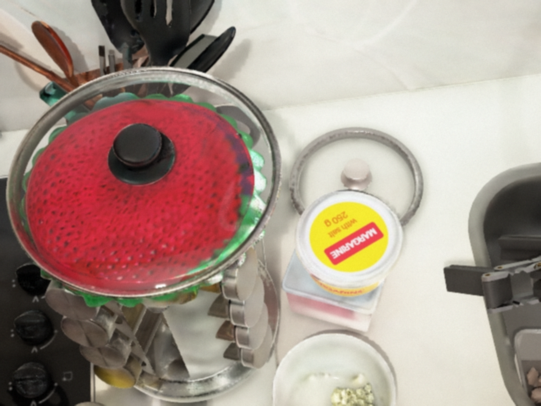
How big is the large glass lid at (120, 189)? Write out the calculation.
Actual size ≈ 23.7 cm
Endpoints: (11, 226), (276, 138)
Size in pixels = sqrt((276 - 11)^2 + (226 - 138)^2) = 279 px
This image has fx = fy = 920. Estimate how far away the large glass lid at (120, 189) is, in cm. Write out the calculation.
Distance = focal length * actual size / size in pixels = 920 * 23.7 / 279 = 78.2 cm
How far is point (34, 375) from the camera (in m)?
0.971
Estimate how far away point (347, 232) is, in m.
0.945
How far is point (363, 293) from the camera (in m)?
0.959
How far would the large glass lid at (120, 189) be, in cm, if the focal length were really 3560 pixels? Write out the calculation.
Distance = focal length * actual size / size in pixels = 3560 * 23.7 / 279 = 302.4 cm
